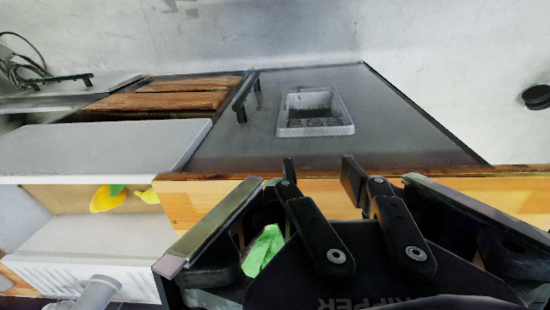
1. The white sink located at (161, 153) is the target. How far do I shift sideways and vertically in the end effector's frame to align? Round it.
17cm to the left, 3cm down
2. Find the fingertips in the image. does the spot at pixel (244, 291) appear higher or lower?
Lower
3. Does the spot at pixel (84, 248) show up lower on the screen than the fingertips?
Yes
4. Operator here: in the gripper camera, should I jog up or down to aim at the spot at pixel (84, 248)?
Down
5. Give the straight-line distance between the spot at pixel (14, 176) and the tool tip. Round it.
Approximately 35cm
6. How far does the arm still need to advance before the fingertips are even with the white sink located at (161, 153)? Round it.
Approximately 10cm
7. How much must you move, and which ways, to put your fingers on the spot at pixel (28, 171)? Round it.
33cm to the left, 4cm down, 9cm forward
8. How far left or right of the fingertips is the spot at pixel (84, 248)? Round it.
34cm to the left
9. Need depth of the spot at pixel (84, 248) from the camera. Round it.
Approximately 36cm
